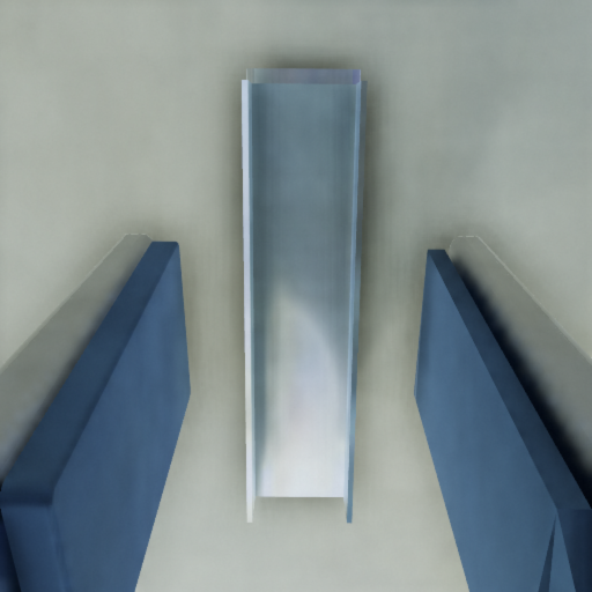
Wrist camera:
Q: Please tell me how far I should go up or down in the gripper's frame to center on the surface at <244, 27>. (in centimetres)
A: Up by 3.3 centimetres.
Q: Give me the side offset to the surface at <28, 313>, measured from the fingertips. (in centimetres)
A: Left by 3.9 centimetres.
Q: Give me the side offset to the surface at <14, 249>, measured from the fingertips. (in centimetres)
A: Left by 4.0 centimetres.
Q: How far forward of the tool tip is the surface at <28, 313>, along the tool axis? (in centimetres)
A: Approximately 1.0 centimetres.
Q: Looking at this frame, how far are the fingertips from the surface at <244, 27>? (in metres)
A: Approximately 0.038 metres.
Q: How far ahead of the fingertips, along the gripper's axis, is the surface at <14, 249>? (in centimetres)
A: Approximately 1.1 centimetres.
